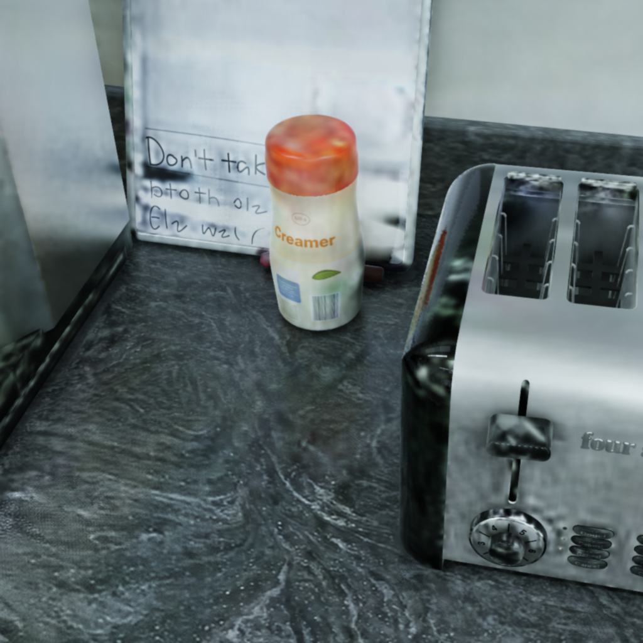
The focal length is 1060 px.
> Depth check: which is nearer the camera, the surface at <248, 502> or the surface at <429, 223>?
The surface at <248, 502>
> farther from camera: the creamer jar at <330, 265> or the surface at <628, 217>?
The creamer jar at <330, 265>
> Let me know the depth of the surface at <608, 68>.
About 91.9 cm
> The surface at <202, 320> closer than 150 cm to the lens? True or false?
True
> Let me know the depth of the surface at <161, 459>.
About 80.2 cm
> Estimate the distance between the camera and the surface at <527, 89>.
About 95.1 cm
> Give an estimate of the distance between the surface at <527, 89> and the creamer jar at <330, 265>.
About 25.6 cm
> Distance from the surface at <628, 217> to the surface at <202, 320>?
About 37.7 cm
